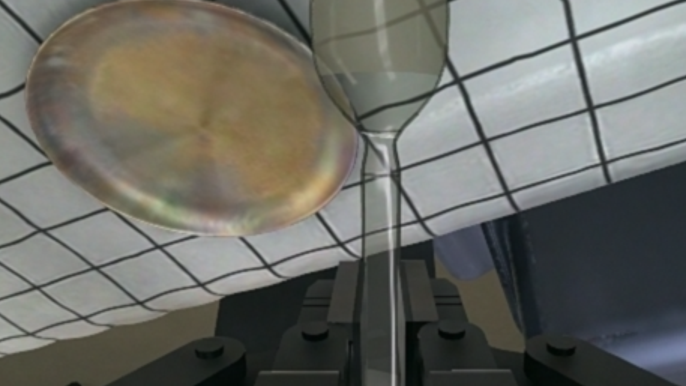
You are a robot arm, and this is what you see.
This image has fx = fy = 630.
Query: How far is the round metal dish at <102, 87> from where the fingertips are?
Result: 0.172 m.
